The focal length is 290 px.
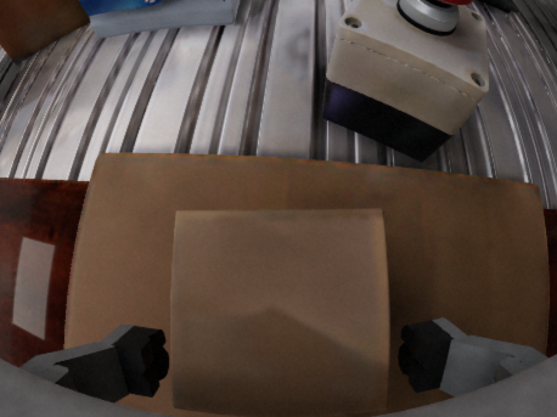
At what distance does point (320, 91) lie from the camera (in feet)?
0.610

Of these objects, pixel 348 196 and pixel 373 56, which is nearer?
pixel 373 56

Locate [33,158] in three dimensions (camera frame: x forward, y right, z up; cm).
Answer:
(16.6, -19.3, 3.7)

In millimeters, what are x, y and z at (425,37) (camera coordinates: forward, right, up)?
(96, 63, 73)

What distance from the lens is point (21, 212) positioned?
0.500 ft

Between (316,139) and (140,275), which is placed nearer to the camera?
(140,275)

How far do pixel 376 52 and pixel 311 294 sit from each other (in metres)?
0.097

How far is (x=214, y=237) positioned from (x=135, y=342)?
0.040m

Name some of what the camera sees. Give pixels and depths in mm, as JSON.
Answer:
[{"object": "small block", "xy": [262, 325], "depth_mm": 68}]

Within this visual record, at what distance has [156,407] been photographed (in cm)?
11.1

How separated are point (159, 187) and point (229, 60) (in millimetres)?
105

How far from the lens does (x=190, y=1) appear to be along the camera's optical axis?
17.1 cm

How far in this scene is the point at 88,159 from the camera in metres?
0.163

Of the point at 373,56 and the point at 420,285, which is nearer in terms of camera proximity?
the point at 373,56

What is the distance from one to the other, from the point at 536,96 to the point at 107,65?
38.3cm

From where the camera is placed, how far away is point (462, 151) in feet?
0.521

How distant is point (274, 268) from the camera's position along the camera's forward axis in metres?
0.072

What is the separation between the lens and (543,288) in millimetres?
120
